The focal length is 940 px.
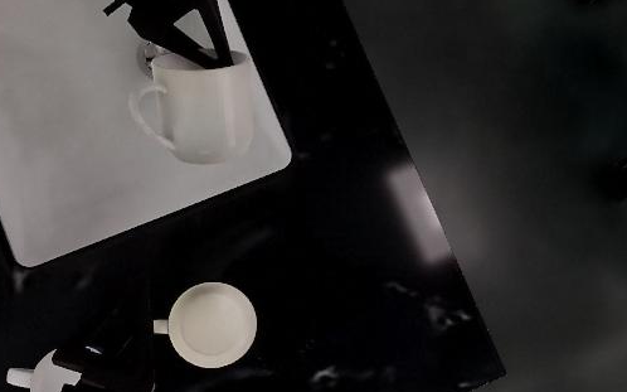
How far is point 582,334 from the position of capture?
1.531m

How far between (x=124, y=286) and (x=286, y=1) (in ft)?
1.553

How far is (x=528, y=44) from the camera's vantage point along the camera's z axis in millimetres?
1616

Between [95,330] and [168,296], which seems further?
[168,296]

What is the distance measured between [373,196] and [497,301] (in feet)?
1.989

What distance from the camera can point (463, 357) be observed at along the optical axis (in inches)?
38.45

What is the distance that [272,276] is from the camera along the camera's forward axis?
979 mm

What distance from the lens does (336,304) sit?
0.978 m

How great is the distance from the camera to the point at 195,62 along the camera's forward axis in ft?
2.597

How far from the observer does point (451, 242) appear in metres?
1.544

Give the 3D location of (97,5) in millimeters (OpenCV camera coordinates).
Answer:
(-264, -233, 1173)

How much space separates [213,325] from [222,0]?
15.69 inches

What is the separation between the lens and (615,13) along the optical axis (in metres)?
1.638

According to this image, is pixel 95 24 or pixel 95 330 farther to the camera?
pixel 95 24

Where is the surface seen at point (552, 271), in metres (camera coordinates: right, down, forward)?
(0.395, 0.125, 1.546)

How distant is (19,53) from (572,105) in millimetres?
912

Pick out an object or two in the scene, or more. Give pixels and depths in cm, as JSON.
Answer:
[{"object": "white mug", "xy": [204, 334], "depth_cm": 86.9}]

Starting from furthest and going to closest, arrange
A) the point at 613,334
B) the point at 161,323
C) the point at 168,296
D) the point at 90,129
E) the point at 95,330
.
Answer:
the point at 613,334
the point at 90,129
the point at 168,296
the point at 161,323
the point at 95,330
